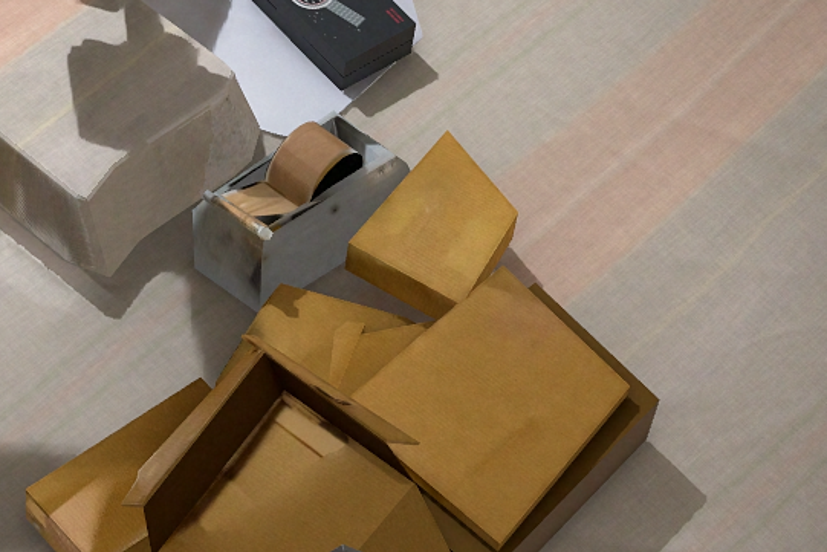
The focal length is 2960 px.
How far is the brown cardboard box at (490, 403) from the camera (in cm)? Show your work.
True size: about 18.6 cm
Edges: (420, 336), (563, 472)
Apparent size = sqrt((563 - 420)^2 + (472 - 336)^2) = 197 px
Depth = focal length * true size / apparent size = 2960 * 18.6 / 197 = 279.5 cm
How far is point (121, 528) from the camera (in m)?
2.578
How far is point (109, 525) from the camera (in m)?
2.578
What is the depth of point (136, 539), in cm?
257.3
